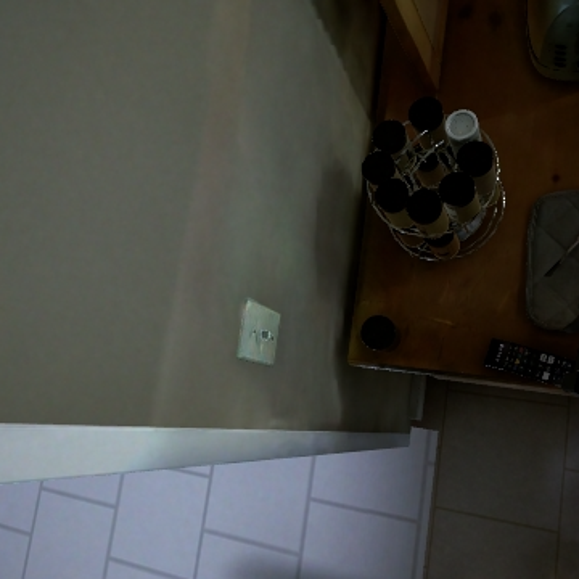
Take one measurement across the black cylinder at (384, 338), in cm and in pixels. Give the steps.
Physical span ≈ 6.4 cm
Edge pixels: (366, 320), (394, 348)
Span in the image = √((394 - 366)² + (348 - 320)²) = 40 px
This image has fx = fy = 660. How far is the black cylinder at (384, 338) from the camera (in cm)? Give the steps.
Depth = focal length × physical span / span in the image = 660 × 6.4 / 40 = 105.6 cm
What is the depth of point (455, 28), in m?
1.129
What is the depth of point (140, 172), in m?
0.543
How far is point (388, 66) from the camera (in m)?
1.167
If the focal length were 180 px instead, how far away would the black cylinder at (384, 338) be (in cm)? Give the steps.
Depth = focal length × physical span / span in the image = 180 × 6.4 / 40 = 28.8 cm
